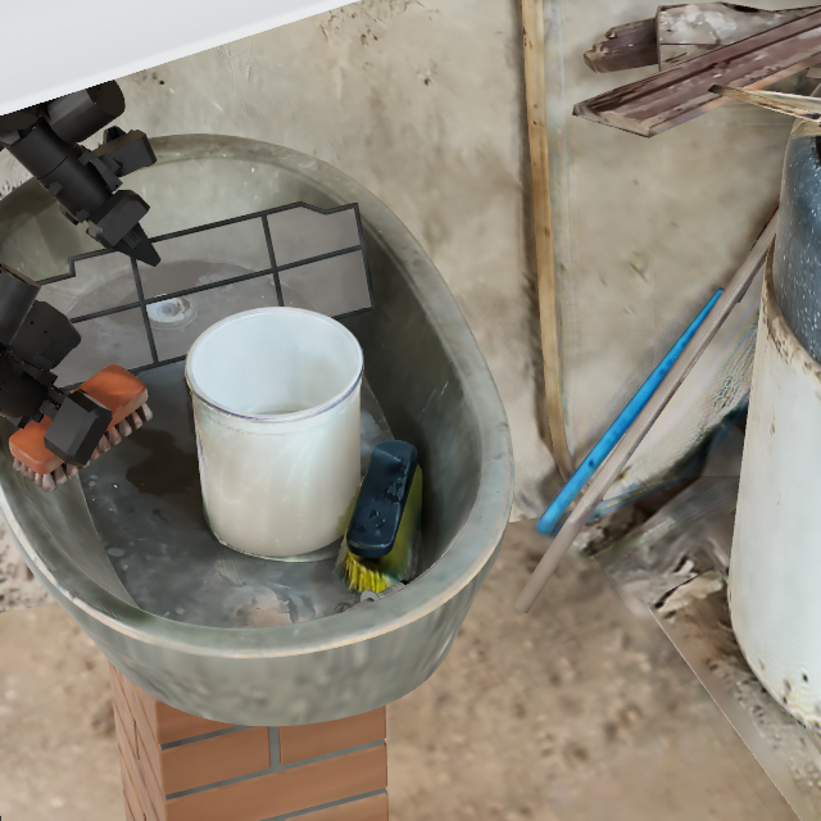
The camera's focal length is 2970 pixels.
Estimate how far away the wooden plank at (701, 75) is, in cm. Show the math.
Real span ≈ 6.6 cm
Edges: (694, 57), (714, 108)
Span in pixels = √((714 − 694)² + (108 − 57)²) = 55 px
Distance = focal length × real span / span in pixels = 2970 × 6.6 / 55 = 356.4 cm
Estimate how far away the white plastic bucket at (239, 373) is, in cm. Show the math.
Real span ≈ 25.3 cm
Edges: (274, 306), (274, 555)
Span in pixels = 555 − 306 = 249 px
Distance = focal length × real span / span in pixels = 2970 × 25.3 / 249 = 301.8 cm
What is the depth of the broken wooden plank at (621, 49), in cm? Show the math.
Real span ≈ 5.4 cm
Edges: (617, 25), (625, 69)
Span in pixels = √((625 − 617)² + (69 − 25)²) = 45 px
Distance = focal length × real span / span in pixels = 2970 × 5.4 / 45 = 356.4 cm
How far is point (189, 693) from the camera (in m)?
2.865
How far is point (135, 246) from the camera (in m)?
3.105
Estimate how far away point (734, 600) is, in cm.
390.5
